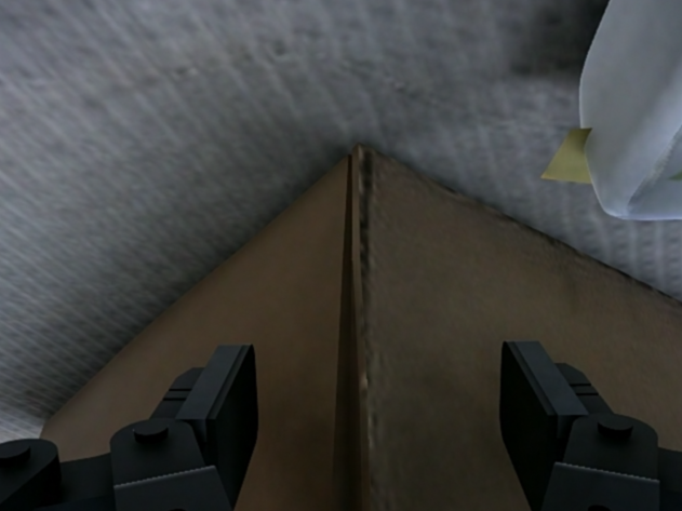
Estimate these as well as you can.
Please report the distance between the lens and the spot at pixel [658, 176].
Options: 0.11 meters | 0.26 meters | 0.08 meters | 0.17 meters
0.11 meters
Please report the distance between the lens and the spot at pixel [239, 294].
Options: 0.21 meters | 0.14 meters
0.21 meters
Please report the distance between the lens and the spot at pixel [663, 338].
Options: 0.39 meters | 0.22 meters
0.22 meters
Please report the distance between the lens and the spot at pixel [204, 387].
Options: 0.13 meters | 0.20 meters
0.13 meters
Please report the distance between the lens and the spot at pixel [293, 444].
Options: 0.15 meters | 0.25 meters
0.15 meters
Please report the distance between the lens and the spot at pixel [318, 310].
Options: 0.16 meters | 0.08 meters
0.16 meters
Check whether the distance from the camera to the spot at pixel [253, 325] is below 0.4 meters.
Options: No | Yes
Yes
